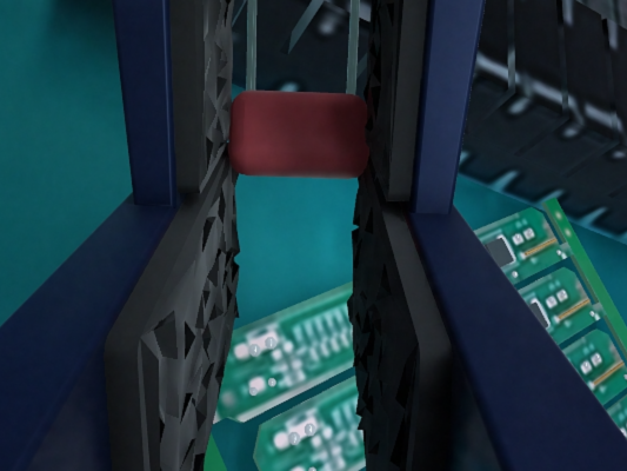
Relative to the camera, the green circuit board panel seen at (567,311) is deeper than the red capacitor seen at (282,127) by 8 centimeters.
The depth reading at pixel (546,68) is 15 centimeters.
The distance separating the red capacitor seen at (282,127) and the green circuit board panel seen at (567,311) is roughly 11 centimeters.
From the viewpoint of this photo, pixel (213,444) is 11 centimeters away.
